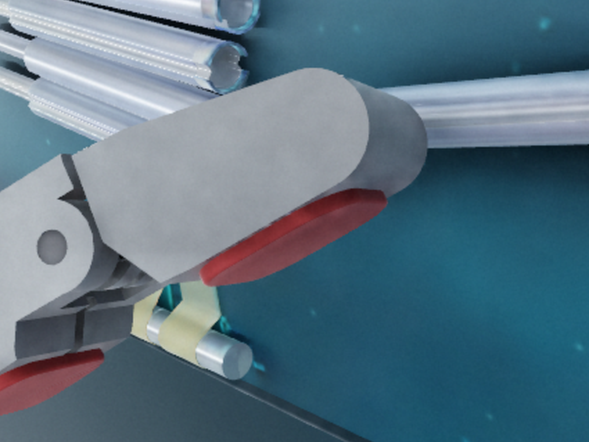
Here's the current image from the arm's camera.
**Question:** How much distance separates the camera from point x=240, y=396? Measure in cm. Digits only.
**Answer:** 160.8

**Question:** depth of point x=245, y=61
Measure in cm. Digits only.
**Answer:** 24.2

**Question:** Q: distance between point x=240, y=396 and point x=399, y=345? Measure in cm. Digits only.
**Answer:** 140.2

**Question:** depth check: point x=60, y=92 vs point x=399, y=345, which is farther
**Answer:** point x=60, y=92

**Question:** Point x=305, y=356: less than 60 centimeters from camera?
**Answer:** yep

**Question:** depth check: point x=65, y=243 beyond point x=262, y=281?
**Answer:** nope

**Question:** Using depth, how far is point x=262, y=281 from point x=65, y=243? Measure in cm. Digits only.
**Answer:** 9.8

